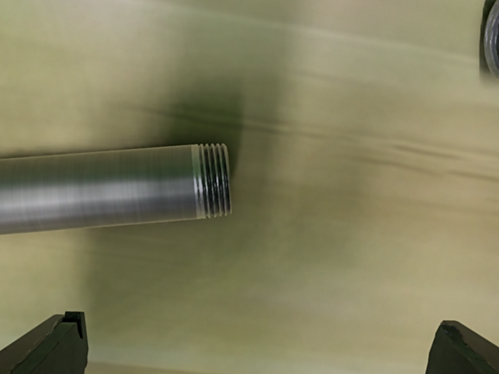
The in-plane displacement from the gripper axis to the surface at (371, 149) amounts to 5.6 centimetres right and 3.8 centimetres down.
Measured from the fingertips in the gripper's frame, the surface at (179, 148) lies 3.0 centimetres left, 2.7 centimetres down and 13.7 centimetres forward.
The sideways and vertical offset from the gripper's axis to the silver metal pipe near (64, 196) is 7.4 centimetres left and 3.9 centimetres down.
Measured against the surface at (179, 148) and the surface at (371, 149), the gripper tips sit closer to the surface at (179, 148).
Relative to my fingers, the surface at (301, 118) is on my right.
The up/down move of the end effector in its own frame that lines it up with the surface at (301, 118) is 2.4 centimetres down.
